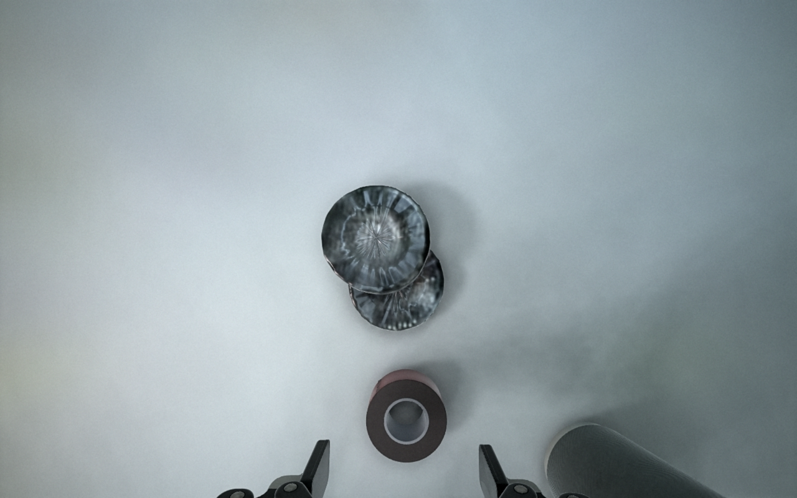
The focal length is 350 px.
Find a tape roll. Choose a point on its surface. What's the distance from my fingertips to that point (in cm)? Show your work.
Where the fingertips would meet: pixel (403, 451), depth ≈ 19.4 cm
Tape roll: pixel (398, 444), depth ≈ 22.7 cm
Forward = object depth − fingertip depth = 22.7 − 19.4 = 3.3 cm
Right of the fingertips ≈ -0.3 cm
Down from the fingertips ≈ 1.4 cm
Distance = √(forward² + right² + down²) = √(3.3² + (-0.3)² + 1.4²) = 3.6 cm
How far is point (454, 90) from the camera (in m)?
0.267
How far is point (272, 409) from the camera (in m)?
0.255
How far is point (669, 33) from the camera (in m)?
0.270
